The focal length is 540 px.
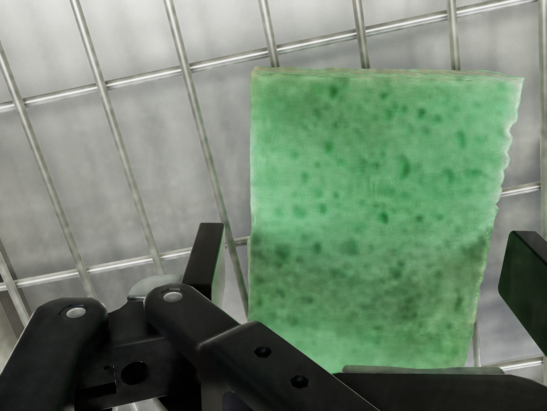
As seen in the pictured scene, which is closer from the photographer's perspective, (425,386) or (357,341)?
(425,386)

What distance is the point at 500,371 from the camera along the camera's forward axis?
0.319ft

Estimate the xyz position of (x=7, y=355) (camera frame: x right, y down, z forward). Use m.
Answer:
(-0.114, 0.064, 0.229)

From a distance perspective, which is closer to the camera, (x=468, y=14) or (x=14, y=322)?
(x=468, y=14)

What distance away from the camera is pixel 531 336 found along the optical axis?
142mm

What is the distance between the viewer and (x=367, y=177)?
0.160 metres

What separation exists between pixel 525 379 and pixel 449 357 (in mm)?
94

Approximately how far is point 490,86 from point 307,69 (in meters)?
0.052

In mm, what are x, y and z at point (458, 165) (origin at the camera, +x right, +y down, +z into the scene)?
(55, -12, 159)

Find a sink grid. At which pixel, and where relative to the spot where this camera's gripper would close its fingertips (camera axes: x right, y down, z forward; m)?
(65, 93), offset (-0.092, -0.045, -0.002)

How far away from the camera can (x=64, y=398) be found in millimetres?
86

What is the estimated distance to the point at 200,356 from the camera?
0.095m

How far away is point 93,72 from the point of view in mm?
163

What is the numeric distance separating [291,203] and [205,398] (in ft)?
0.252

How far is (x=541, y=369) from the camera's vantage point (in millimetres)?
243

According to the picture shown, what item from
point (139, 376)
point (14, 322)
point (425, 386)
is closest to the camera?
point (425, 386)

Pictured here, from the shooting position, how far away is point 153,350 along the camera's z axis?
0.356 ft

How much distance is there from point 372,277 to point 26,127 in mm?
120
